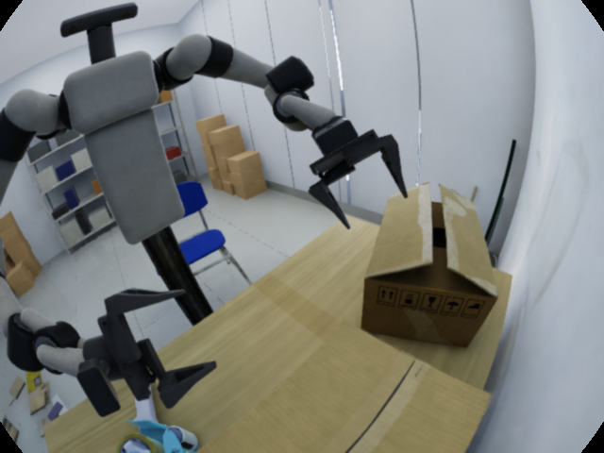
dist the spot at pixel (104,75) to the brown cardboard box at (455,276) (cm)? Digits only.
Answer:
73.6
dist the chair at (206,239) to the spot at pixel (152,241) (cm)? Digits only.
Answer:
81.9
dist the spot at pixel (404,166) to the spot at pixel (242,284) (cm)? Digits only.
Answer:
142.4
